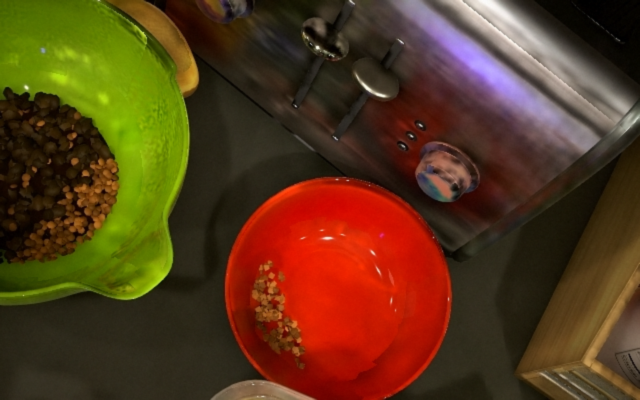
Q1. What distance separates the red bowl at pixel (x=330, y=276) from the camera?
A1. ~502 millimeters.

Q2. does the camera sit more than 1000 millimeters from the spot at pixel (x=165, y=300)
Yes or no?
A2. No.

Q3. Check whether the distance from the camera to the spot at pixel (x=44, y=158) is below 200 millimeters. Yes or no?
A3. No.

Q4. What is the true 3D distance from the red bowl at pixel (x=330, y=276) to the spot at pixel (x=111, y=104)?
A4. ~183 millimeters.

